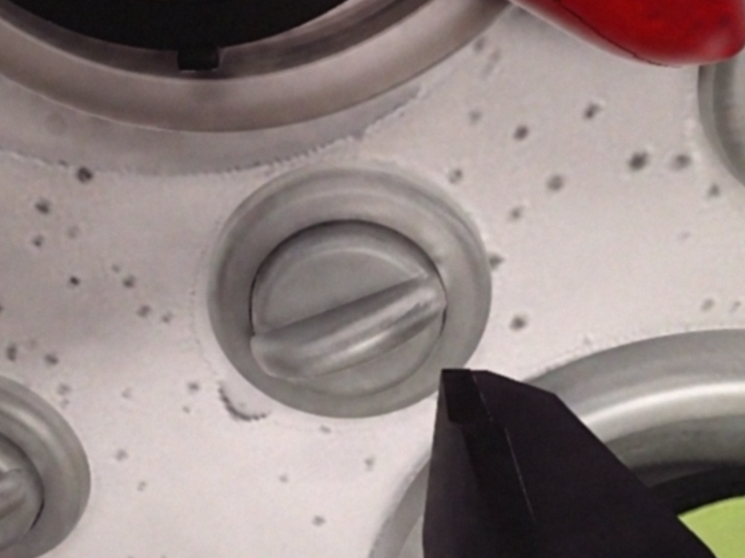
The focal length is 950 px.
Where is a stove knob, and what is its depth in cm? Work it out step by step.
Location: (369, 308)
Edges: (252, 306), (442, 312)
Apparent size = sqrt((442 - 252)^2 + (312 - 306)^2) = 190 px
True size: about 3.4 cm
Distance = focal length * true size / apparent size = 950 * 3.4 / 190 = 17.0 cm
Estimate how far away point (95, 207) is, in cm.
18.2
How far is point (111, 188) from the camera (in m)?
0.180
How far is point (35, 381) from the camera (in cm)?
20.4
